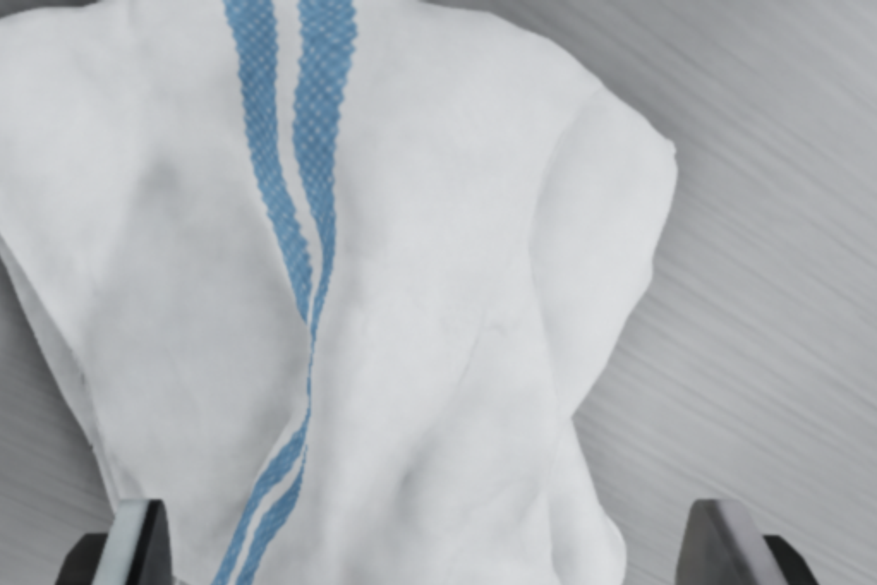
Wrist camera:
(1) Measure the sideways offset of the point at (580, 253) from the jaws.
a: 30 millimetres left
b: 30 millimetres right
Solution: b
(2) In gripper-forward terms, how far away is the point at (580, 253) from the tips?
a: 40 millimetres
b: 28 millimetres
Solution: b
